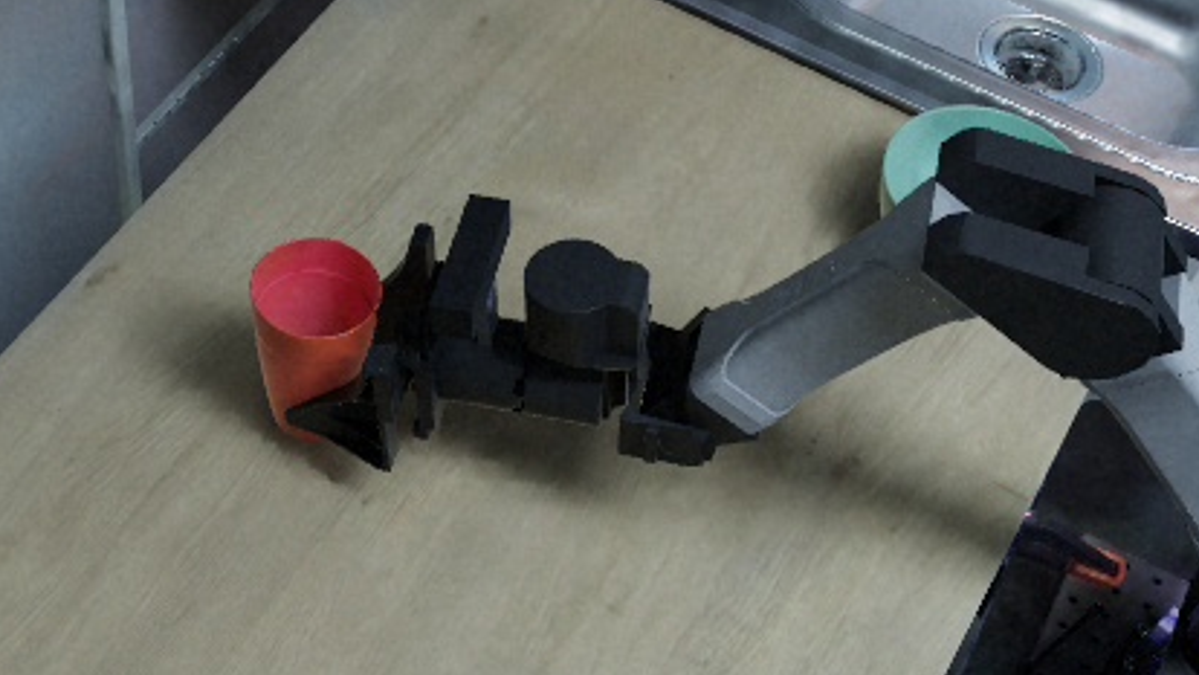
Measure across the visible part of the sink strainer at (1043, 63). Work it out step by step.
Real span ≈ 8.0 cm
Edges: (996, 47), (1079, 75)
Apparent span = √((1079 - 996)² + (75 - 47)²) = 88 px
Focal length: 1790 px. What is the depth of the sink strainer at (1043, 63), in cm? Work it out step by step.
Depth = focal length × real span / apparent span = 1790 × 8.0 / 88 = 162.7 cm
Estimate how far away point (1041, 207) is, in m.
0.922
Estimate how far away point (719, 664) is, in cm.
113.5
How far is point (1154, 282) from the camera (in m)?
0.893
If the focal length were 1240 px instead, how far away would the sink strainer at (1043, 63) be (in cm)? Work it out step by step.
Depth = focal length × real span / apparent span = 1240 × 8.0 / 88 = 112.7 cm
